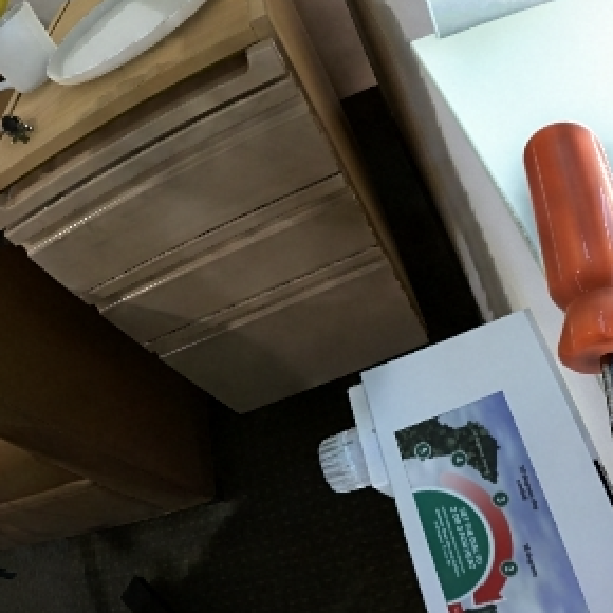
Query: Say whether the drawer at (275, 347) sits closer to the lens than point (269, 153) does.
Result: no
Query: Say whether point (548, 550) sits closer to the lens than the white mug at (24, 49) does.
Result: yes
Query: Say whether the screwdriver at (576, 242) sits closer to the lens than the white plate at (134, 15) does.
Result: yes
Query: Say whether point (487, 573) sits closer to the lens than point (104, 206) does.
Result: yes
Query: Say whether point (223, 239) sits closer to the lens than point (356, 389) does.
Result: no
